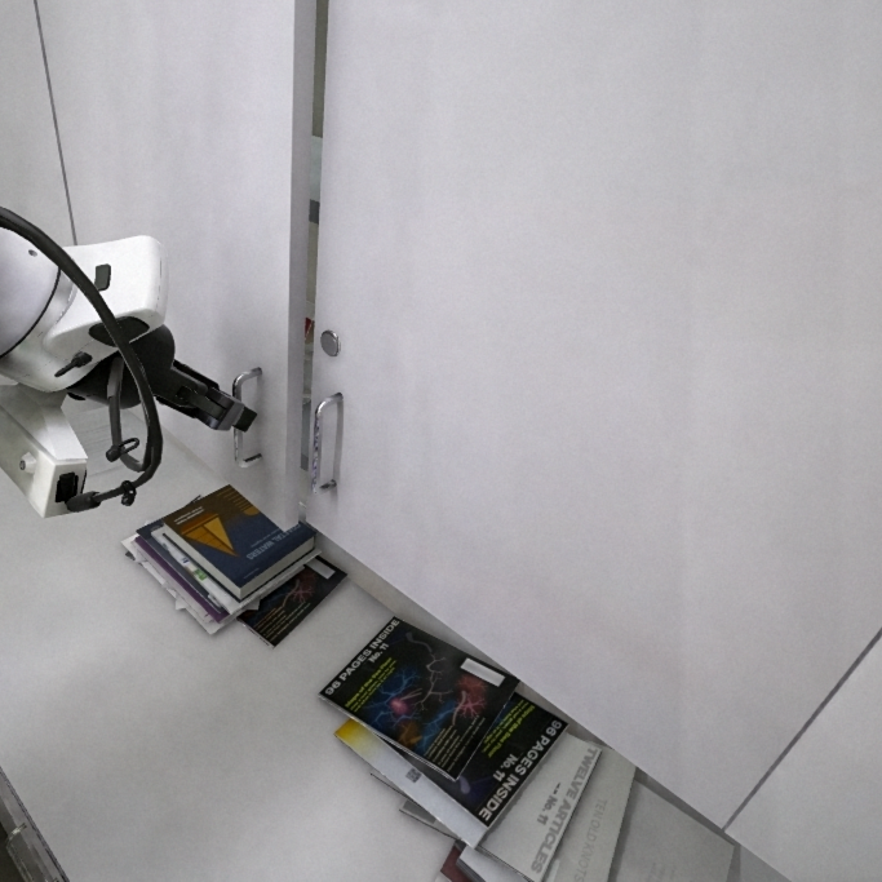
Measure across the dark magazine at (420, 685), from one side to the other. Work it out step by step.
Actual size ≈ 19.7 cm
Edges: (387, 739), (447, 643)
Apparent size = √((447 − 387)² + (739 − 643)²) = 113 px
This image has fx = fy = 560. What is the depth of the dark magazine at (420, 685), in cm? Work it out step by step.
Distance = focal length × actual size / apparent size = 560 × 19.7 / 113 = 97.6 cm
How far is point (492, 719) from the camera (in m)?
0.87
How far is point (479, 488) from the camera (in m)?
0.45
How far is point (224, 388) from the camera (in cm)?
59.4
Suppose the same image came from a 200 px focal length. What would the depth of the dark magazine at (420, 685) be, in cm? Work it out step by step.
Distance = focal length × actual size / apparent size = 200 × 19.7 / 113 = 34.9 cm
